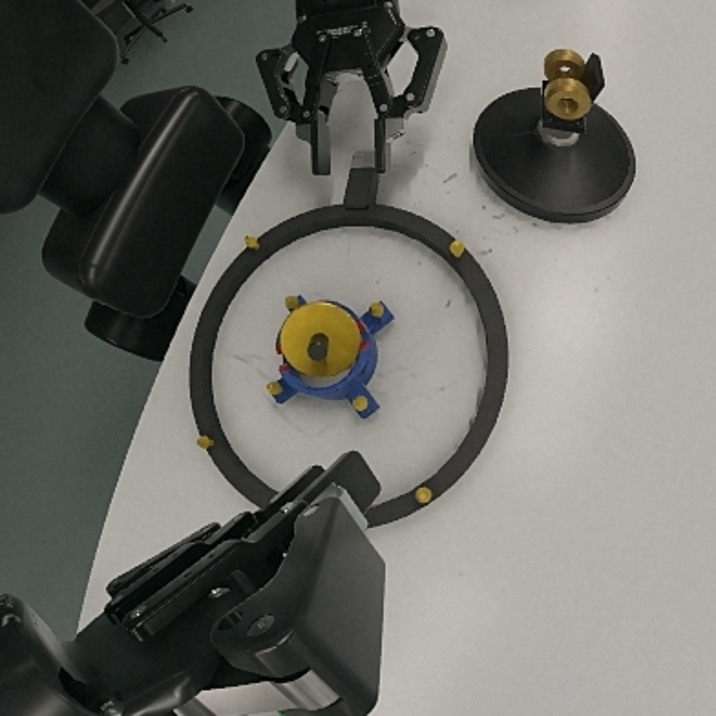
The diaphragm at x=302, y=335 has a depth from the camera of 24 centimetres.
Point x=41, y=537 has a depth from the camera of 127 centimetres.
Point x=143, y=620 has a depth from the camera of 7 centimetres.
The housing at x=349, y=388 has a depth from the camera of 25 centimetres.
